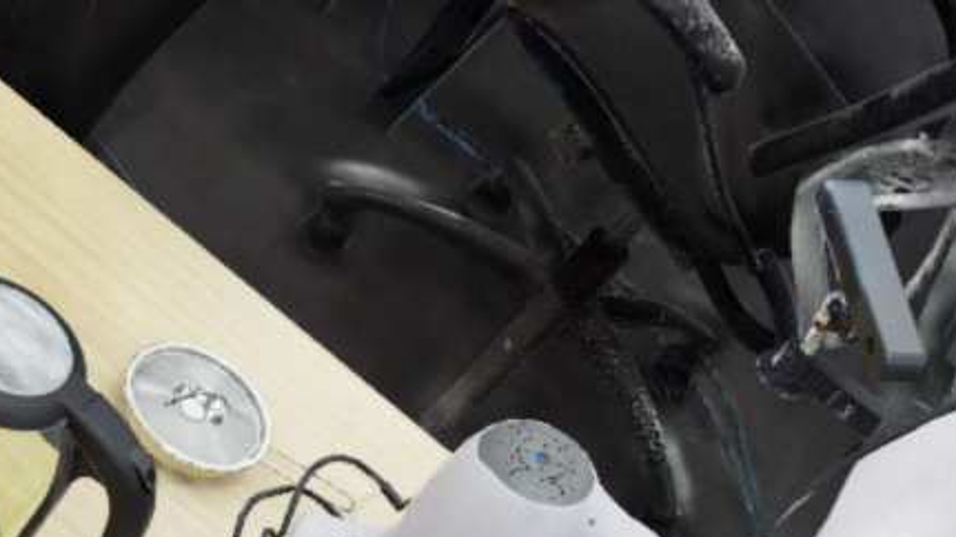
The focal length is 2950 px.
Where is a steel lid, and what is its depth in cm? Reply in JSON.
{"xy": [171, 391], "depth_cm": 220.4}
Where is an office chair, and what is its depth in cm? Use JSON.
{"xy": [753, 178], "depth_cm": 334.3}
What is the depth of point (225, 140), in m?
3.67
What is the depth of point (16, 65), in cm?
271.3
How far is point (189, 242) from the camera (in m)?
2.35
